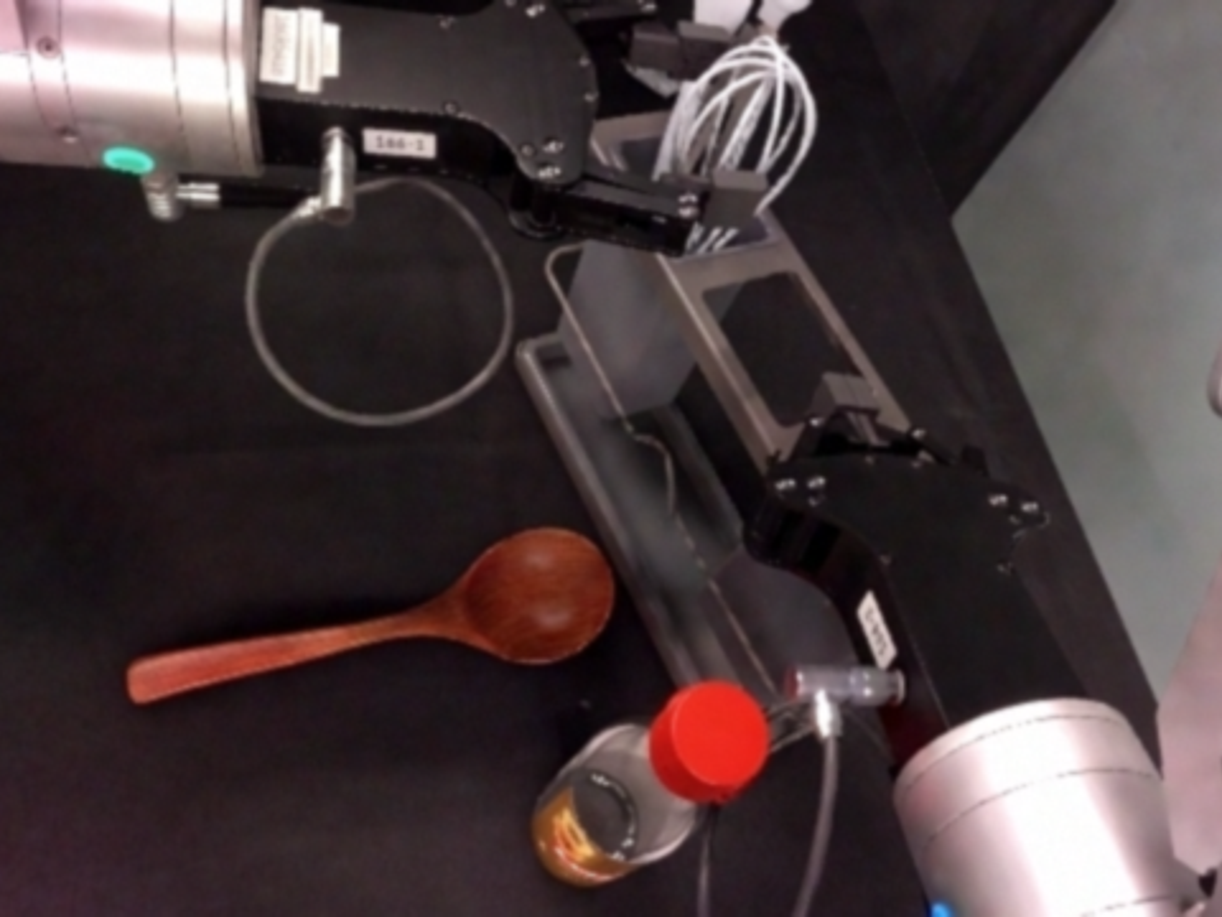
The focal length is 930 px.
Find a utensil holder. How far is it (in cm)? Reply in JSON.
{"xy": [681, 296], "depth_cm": 33.7}
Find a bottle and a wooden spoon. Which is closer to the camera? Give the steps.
Bottle: at (678, 773), depth ~ 25.0 cm
Wooden spoon: at (523, 582), depth ~ 43.3 cm
Compare the depths: 25.0 < 43.3
Closer to the camera: bottle
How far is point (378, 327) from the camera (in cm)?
48.2
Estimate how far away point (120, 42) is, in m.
0.24
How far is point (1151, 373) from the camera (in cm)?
84.2
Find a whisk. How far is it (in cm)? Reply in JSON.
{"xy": [780, 67], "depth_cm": 28.4}
